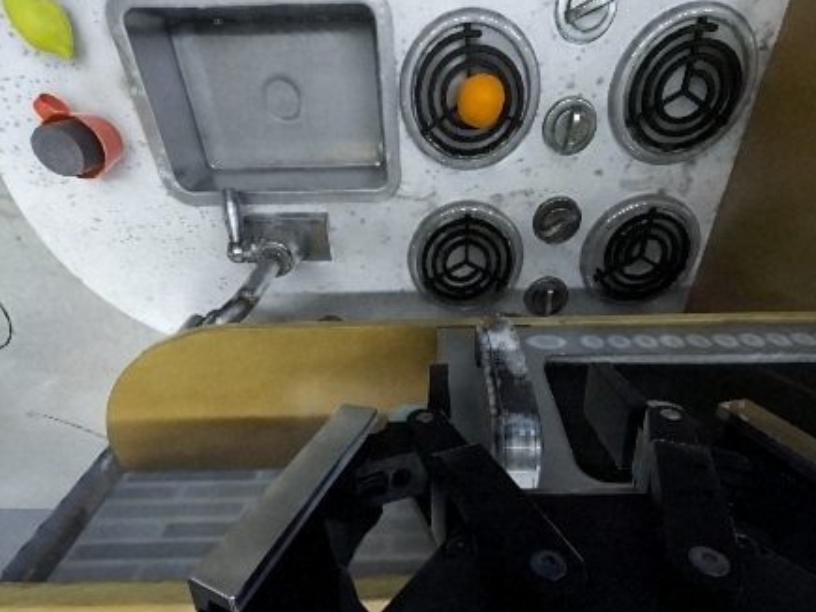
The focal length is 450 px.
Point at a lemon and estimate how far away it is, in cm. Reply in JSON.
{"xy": [36, 23], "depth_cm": 37.1}
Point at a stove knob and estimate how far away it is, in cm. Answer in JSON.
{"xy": [580, 12], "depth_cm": 38.3}
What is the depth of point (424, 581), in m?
0.08
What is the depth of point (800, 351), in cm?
27.1
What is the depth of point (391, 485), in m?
0.12
